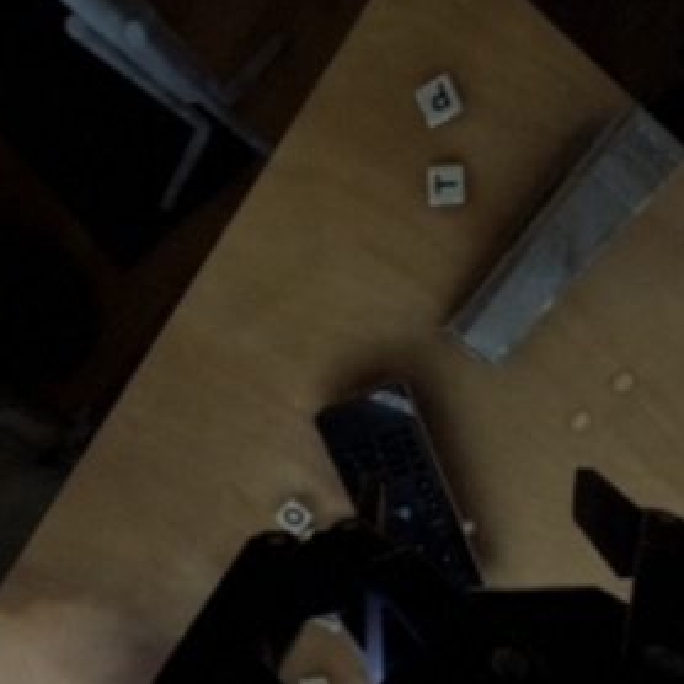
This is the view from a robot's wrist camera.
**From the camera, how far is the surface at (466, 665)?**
The camera is 0.058 m from the surface at (466, 665).

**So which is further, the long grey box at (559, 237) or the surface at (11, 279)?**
The surface at (11, 279).

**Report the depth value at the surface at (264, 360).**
0.261 m from the camera.

